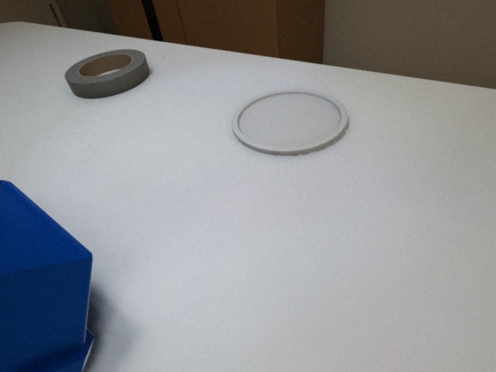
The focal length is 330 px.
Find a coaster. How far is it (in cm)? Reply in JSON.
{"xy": [261, 130], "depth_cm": 27.8}
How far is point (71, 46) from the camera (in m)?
0.518
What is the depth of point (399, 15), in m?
1.344
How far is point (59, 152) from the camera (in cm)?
29.5
